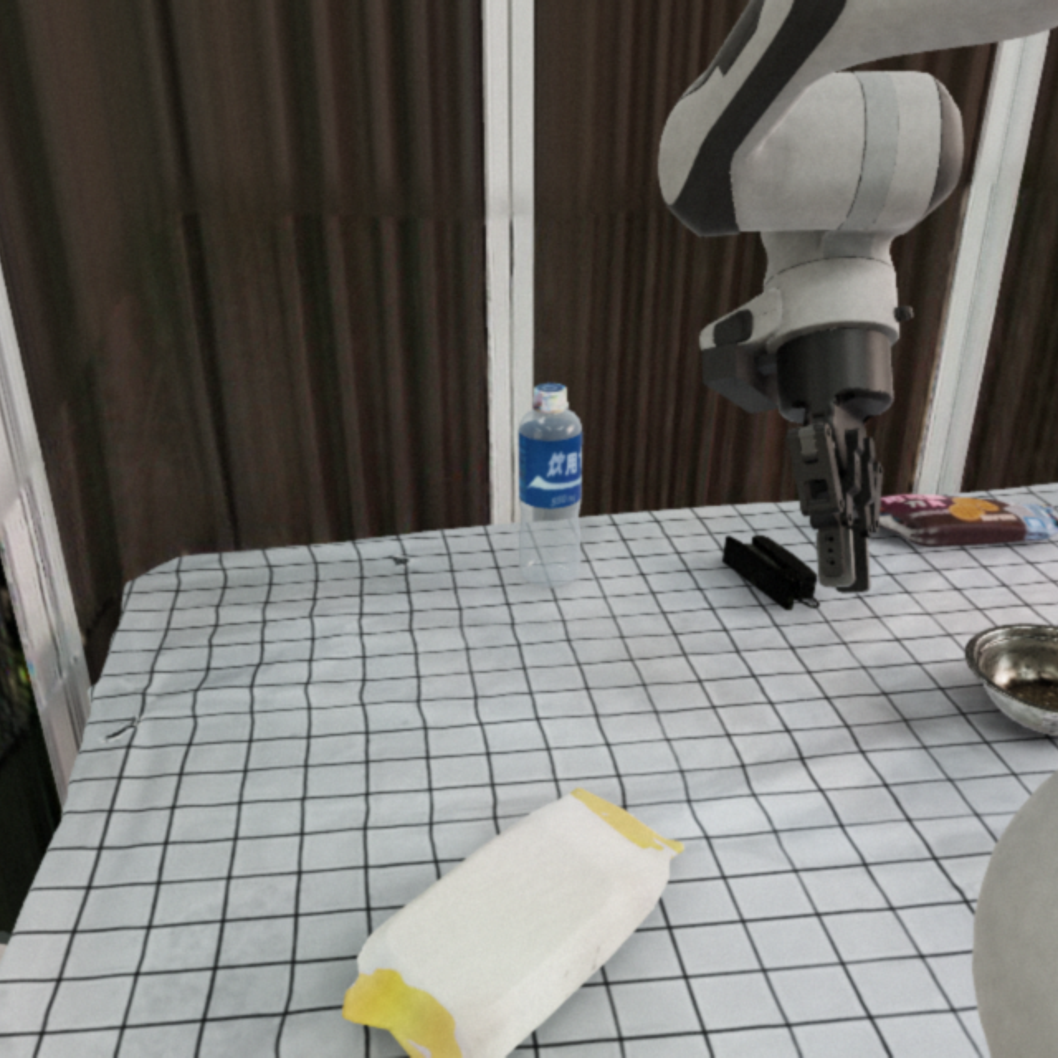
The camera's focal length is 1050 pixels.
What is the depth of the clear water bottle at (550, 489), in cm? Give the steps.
True span ≈ 17.9 cm
Endpoints: (550, 413), (550, 588)
Apparent span = 588 − 413 = 175 px
Distance from the camera = focal length × true span ÷ apparent span = 1050 × 17.9 ÷ 175 = 107.4 cm
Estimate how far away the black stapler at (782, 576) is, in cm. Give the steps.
True span ≈ 11.9 cm
Endpoints: (728, 535), (819, 605)
Apparent span = √((819 − 728)² + (605 − 535)²) = 115 px
Distance from the camera = focal length × true span ÷ apparent span = 1050 × 11.9 ÷ 115 = 108.7 cm
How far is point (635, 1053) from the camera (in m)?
0.589
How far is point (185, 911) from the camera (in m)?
0.702
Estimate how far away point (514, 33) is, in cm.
103.8
